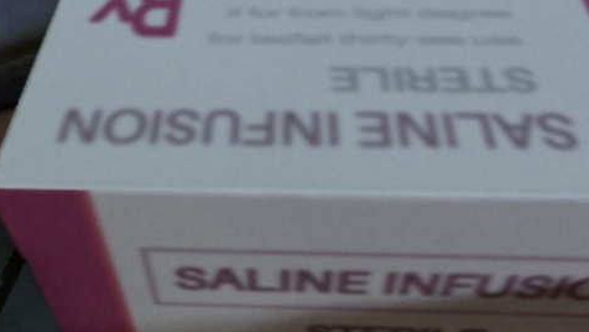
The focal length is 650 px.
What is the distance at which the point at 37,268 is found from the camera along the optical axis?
0.072m

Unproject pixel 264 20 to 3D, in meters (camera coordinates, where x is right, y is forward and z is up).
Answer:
(-0.004, 0.078, 0.018)

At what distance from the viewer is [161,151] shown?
0.064m

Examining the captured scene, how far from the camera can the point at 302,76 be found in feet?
0.236

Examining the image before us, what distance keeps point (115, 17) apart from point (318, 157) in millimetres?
33

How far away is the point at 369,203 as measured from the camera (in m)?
0.062

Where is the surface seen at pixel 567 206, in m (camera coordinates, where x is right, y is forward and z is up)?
(0.025, 0.063, -0.004)

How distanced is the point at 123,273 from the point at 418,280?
0.033m

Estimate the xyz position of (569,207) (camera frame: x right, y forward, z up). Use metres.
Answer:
(0.025, 0.063, -0.004)

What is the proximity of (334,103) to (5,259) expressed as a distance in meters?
0.039

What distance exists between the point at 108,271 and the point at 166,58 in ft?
0.082

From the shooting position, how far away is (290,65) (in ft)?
0.240

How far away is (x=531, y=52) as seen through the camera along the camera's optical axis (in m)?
0.075

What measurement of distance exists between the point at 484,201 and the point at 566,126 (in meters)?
0.013

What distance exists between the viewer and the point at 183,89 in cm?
7.0

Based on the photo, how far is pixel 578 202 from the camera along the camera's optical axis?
0.062 m

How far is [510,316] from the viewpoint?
79mm
